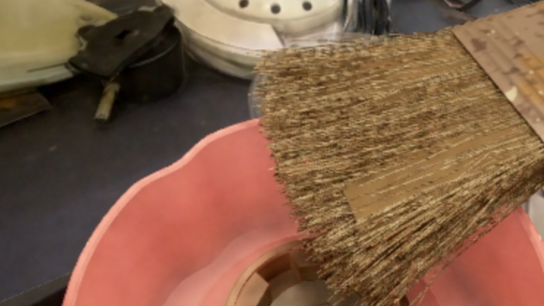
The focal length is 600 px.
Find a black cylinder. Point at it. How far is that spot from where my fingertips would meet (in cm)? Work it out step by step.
Where the fingertips would meet: pixel (319, 281), depth ≈ 12.2 cm
Black cylinder: pixel (138, 46), depth ≈ 34.6 cm
Ahead = object depth - fingertip depth = 34.6 - 12.2 = 22.4 cm
Right of the fingertips ≈ -11.5 cm
Down from the fingertips ≈ -6.9 cm
Straight-line distance = √(ahead² + right² + down²) = √(22.4² + (-11.5)² + (-6.9)²) = 26.1 cm
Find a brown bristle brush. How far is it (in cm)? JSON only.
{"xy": [409, 188], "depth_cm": 9.9}
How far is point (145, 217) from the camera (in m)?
0.12
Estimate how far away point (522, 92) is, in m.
0.11
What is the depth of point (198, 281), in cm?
13.8
